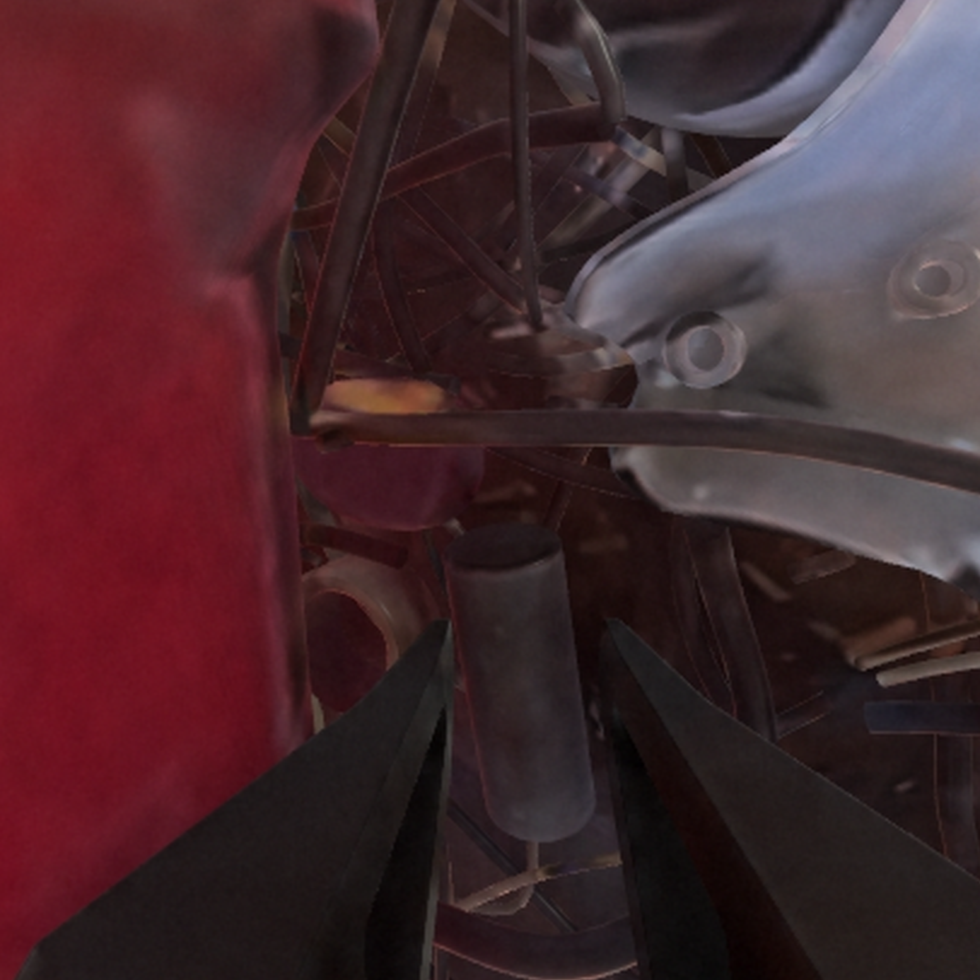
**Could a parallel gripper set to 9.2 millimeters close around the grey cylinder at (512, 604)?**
No

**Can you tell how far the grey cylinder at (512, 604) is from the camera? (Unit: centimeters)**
11 centimeters

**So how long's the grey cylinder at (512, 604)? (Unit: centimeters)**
6 centimeters

